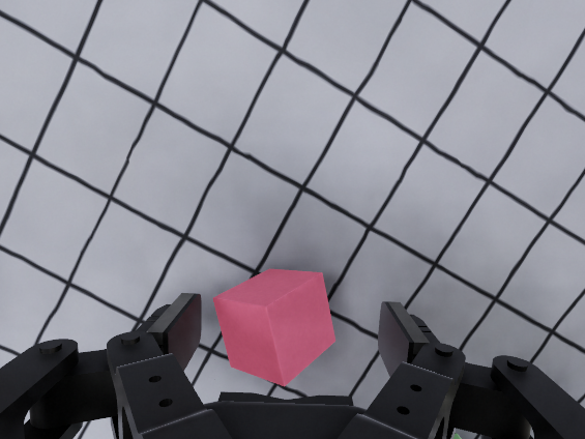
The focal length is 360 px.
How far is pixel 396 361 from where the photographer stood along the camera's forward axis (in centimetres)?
12.2

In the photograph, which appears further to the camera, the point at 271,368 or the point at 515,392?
the point at 271,368

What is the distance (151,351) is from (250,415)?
37 mm

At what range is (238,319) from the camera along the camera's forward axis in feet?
0.479

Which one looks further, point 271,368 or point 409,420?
point 271,368

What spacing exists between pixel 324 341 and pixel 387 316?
3.4 cm

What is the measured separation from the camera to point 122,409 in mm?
79

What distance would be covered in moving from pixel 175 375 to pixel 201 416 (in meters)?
0.019

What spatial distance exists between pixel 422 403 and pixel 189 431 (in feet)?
0.149

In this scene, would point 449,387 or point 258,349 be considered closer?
point 449,387

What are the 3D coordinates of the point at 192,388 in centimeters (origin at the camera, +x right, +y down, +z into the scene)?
(-2.1, 3.6, 7.5)

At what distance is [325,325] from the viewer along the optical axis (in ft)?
0.516

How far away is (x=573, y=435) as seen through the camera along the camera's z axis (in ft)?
0.232

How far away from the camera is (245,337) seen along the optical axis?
0.146 m

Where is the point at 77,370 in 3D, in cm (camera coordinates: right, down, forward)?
(-5.7, 4.1, 9.7)

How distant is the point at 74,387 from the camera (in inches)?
3.75

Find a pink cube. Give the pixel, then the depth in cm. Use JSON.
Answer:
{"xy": [261, 327], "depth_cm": 13.7}

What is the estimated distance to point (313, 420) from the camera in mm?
75
